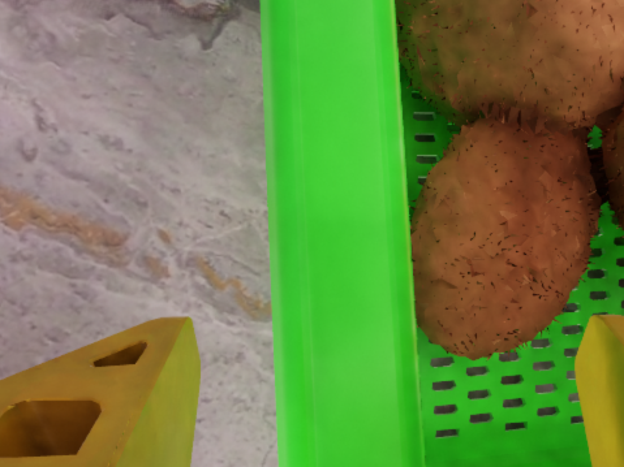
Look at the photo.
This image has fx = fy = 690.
The difference in camera distance, the spot at x=352, y=167 minus the spot at x=51, y=362, is 37 millimetres.
The depth of the spot at x=615, y=134 is 178 millimetres.
The distance between the camera and the spot at x=545, y=323 comes out to 183 millimetres.
In camera coordinates, the spot at x=282, y=147 has a depth of 122 millimetres.
The distance between the lens and the spot at x=503, y=11 is 166 millimetres.
From the lens, the spot at x=7, y=17 is about 210 millimetres away.
